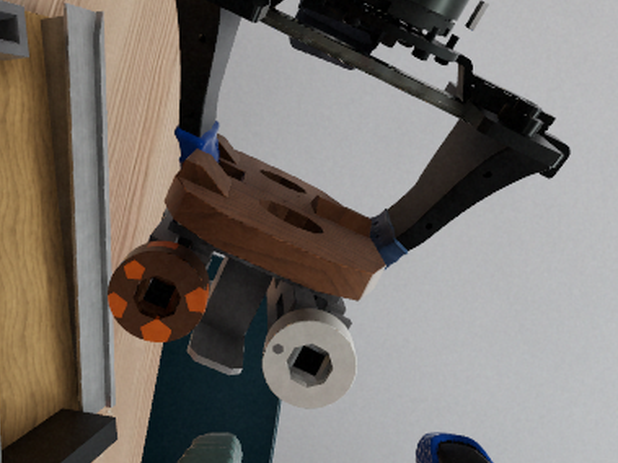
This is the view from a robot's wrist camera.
The white wheel near column 318, row 357 measures 3.2 centimetres across.
Width-wise, the brown wheel near column 142, row 287 comes in at 3.3 centimetres.
Checking the test rail near column 17, row 356 against the brown wheel near column 142, row 287, the one with less depth is the brown wheel.
The camera is separated from the white wheel near column 318, row 357 by 18.4 centimetres.
